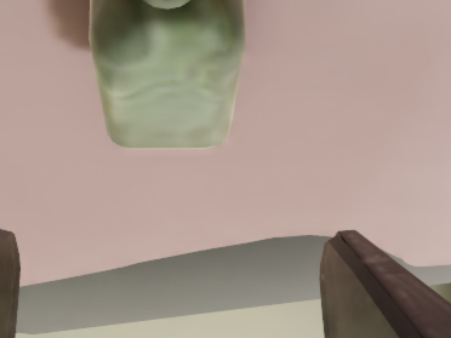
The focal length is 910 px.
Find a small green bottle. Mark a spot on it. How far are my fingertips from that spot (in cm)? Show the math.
Where the fingertips would meet: at (163, 223), depth ~ 14.0 cm
Small green bottle: at (172, 82), depth ~ 15.5 cm
Ahead = object depth - fingertip depth = 15.5 - 14.0 = 1.5 cm
Right of the fingertips ~ 0.2 cm
Down from the fingertips ~ -2.3 cm
Total distance = sqrt(ahead**2 + right**2 + down**2) = sqrt(1.5**2 + 0.2**2 + (-2.3)**2) = 2.8 cm
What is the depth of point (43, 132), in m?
0.240
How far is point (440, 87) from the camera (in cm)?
20.7
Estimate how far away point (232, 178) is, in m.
0.275
